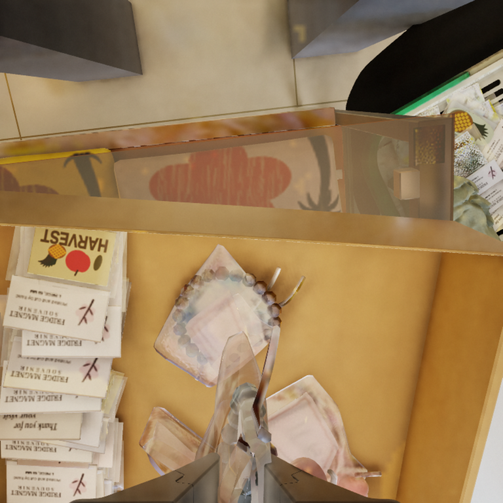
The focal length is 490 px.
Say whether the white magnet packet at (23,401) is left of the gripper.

yes

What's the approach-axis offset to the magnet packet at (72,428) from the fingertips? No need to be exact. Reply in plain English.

To be level with the magnet packet at (72,428), the gripper must still advance 11 cm.

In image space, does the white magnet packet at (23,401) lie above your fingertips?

Yes.

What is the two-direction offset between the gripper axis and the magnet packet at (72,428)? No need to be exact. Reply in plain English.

To center the magnet packet at (72,428) on the tool axis, the gripper moves 11 cm to the left and 4 cm down.

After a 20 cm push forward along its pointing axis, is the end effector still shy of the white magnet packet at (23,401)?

no

